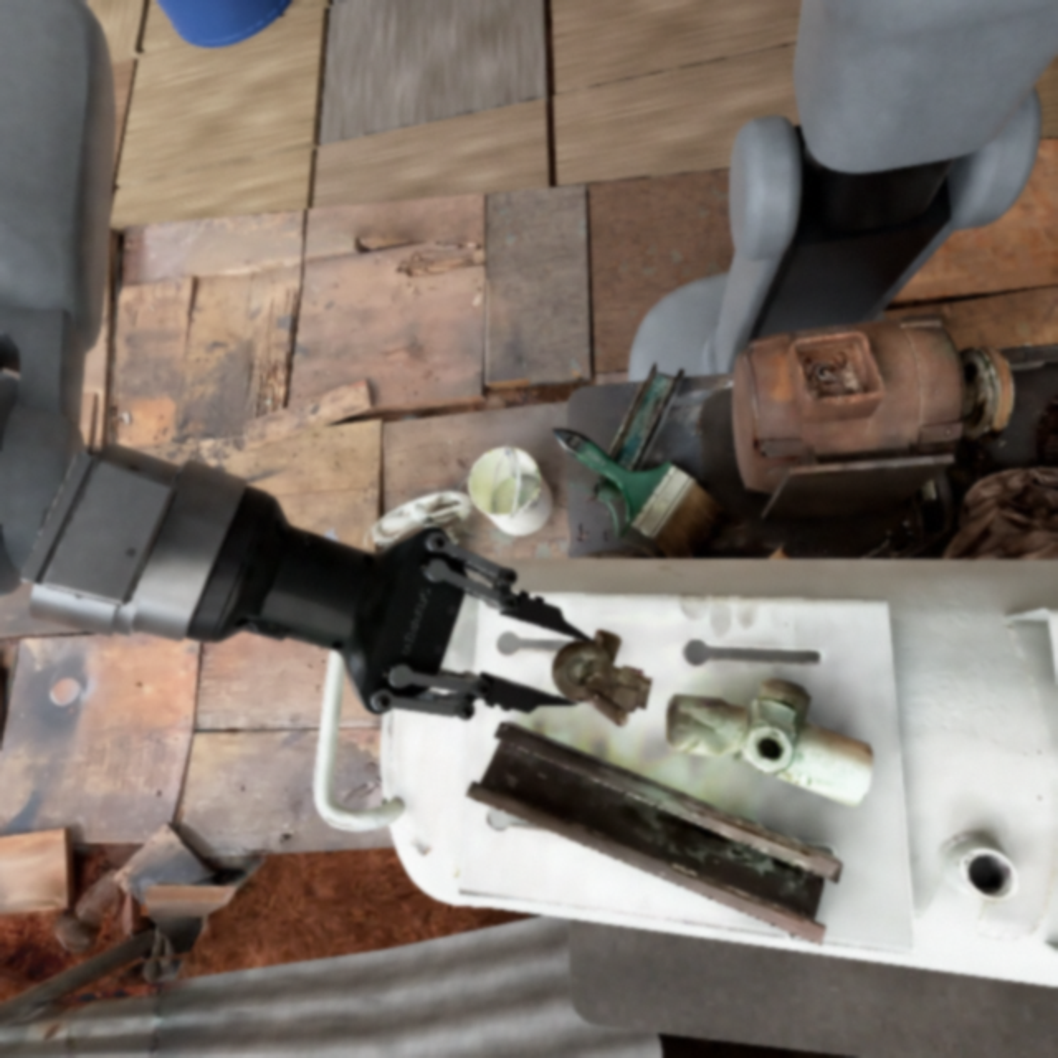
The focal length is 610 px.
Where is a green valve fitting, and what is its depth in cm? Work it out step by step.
Location: (777, 719)
Edge pixels: (759, 773), (787, 681)
Size in the image = √((787 − 759)² + (773 − 681)²) = 96 px
Physical size ≈ 5.3 cm
Distance from the camera = focal length × physical size / size in the image = 610 × 5.3 / 96 = 33.7 cm
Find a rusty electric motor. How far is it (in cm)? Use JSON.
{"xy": [838, 427], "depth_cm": 60.0}
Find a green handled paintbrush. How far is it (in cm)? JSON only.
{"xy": [665, 518], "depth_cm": 74.7}
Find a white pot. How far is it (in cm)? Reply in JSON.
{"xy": [500, 495], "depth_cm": 160.2}
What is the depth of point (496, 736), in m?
0.37
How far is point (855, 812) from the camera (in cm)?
33.9
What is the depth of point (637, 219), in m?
1.75
